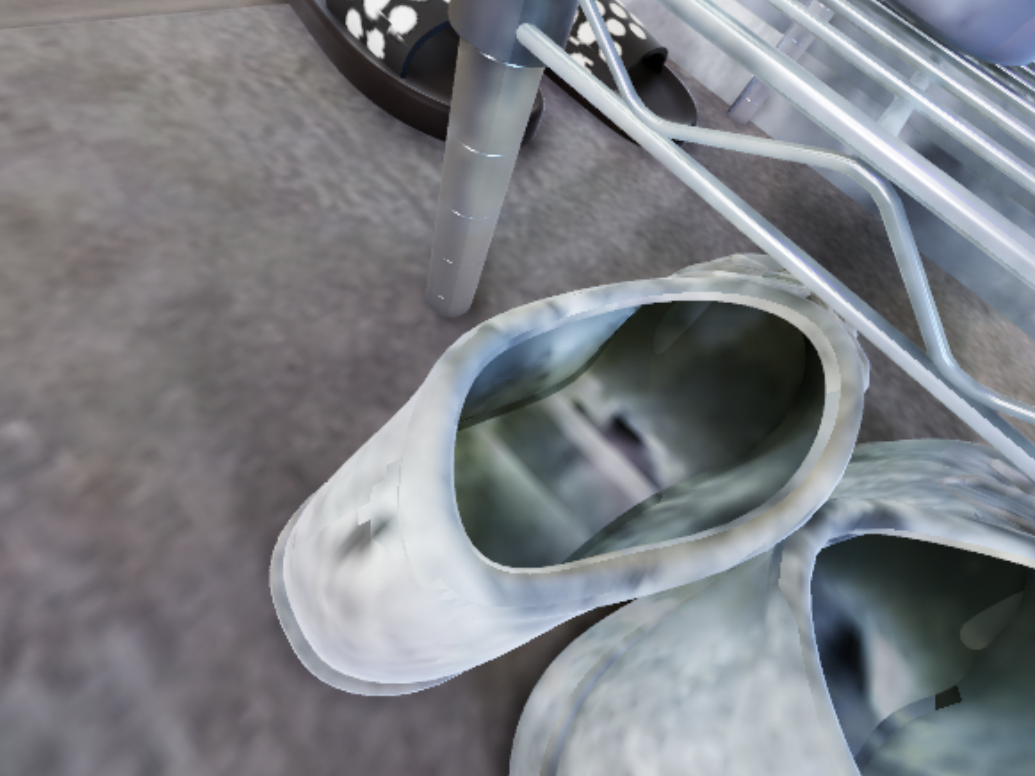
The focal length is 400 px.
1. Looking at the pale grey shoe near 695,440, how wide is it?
About 70 mm
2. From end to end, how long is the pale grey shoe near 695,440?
About 147 mm
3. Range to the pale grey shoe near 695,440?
About 167 mm
